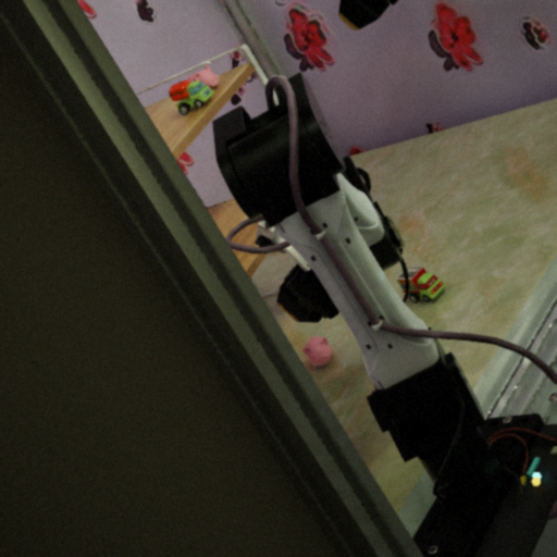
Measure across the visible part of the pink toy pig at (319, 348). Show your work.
Physical size ~ 3.0 cm
Endpoints: (308, 355), (329, 344)
Size in pixels = sqrt((329 - 308)**2 + (355 - 344)**2) = 24 px
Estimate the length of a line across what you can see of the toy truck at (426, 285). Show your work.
Physical size ~ 3.9 cm
Endpoints: (426, 271), (428, 302)
Size in pixels = sqrt((428 - 426)**2 + (302 - 271)**2) = 31 px
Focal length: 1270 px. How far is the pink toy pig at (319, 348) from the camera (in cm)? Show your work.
Distance from the camera = focal length * physical size / size in pixels = 1270 * 3.0 / 24 = 158.8 cm
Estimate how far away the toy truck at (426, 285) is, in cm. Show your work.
Distance from the camera = focal length * physical size / size in pixels = 1270 * 3.9 / 31 = 159.8 cm
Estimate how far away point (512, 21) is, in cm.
195.2
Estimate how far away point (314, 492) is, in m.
0.712
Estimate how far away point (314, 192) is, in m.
1.055
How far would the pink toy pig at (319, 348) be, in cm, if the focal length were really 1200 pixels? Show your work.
Distance from the camera = focal length * physical size / size in pixels = 1200 * 3.0 / 24 = 150.0 cm
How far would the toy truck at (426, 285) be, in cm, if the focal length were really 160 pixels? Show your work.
Distance from the camera = focal length * physical size / size in pixels = 160 * 3.9 / 31 = 20.1 cm
